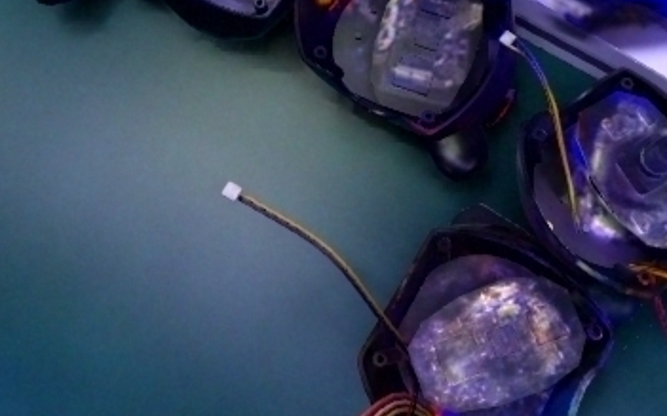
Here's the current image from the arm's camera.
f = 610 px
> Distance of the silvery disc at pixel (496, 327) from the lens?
22.4 centimetres
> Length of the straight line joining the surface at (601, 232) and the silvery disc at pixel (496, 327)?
6.0 centimetres
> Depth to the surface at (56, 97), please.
29.0 centimetres
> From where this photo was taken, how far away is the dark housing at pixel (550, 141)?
24.8 centimetres
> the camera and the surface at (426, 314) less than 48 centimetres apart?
Yep
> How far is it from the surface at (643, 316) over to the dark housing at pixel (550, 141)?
8.3 centimetres
